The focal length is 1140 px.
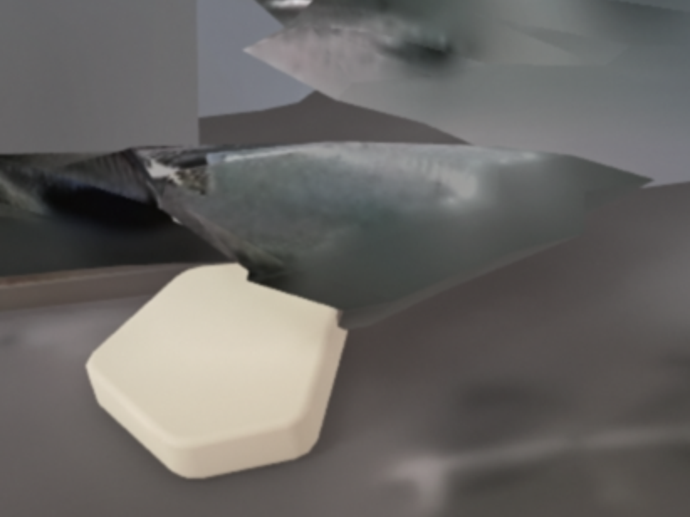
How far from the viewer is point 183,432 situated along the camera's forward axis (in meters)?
0.558

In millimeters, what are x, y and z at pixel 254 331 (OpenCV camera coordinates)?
(-49, 39, 612)

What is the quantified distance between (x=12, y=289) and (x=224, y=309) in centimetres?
14.5

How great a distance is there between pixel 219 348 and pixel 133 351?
0.047 metres

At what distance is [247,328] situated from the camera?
61.5 cm

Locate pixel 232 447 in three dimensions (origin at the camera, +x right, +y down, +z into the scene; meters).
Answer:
(-0.055, 0.092, 0.557)

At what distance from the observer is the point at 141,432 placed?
579 mm

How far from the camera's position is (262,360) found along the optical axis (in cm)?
59.3

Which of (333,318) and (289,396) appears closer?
(289,396)

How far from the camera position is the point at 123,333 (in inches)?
24.63

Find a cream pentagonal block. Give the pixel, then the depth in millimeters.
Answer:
(187, 378), 589 millimeters

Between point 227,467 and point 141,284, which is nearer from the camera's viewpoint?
point 227,467

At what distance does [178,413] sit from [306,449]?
66 mm

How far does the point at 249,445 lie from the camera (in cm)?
55.8

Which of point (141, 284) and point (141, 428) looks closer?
point (141, 428)

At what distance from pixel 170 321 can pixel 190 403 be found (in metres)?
0.070

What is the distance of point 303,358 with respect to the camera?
59.0cm

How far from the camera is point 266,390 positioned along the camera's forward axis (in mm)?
574
